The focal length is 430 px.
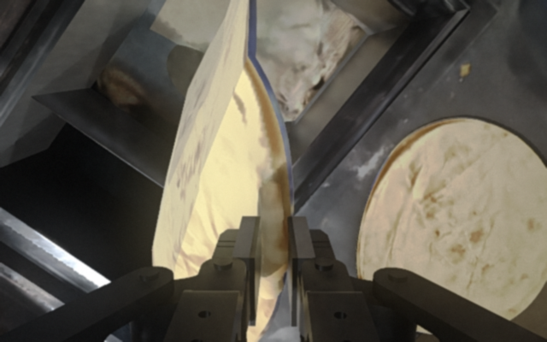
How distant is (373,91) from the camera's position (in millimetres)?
474

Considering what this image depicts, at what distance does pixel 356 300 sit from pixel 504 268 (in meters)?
0.478

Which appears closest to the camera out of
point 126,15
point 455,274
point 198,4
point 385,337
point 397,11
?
point 385,337

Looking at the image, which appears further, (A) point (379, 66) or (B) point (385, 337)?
(A) point (379, 66)

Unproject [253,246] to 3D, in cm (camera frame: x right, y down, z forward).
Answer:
(-0.6, 2.3, 13.0)

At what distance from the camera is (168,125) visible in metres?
0.676

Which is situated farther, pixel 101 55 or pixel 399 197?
pixel 101 55

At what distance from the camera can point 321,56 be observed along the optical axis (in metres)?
0.649

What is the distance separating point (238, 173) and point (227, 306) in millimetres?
89

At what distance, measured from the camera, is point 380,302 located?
0.108 m

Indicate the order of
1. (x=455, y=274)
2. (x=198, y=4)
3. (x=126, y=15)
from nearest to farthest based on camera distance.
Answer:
(x=455, y=274)
(x=126, y=15)
(x=198, y=4)

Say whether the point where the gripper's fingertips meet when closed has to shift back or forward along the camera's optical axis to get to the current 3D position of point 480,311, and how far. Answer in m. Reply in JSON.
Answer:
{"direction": "back", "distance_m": 0.059}

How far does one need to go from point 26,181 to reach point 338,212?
0.412 m

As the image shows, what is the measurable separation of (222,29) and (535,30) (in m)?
0.323

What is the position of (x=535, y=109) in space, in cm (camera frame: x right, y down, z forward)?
(27.5, -6.5, 45.4)

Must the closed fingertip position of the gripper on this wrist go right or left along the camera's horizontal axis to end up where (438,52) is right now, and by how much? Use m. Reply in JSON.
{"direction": "right", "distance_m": 0.167}

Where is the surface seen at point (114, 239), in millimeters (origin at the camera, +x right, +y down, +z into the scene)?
(-220, 96, 602)

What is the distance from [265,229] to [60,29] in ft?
1.354

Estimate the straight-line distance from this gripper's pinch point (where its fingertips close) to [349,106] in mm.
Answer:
349

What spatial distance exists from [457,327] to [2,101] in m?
0.517

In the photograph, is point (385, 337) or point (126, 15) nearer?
point (385, 337)

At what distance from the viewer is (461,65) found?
442 mm

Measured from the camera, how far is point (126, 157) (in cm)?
52.2

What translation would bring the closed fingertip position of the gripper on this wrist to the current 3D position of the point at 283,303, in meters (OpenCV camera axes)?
(0.011, 0.127, 0.349)

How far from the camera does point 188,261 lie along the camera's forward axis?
0.765ft

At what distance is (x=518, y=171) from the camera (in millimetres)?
464

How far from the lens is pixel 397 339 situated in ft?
0.350
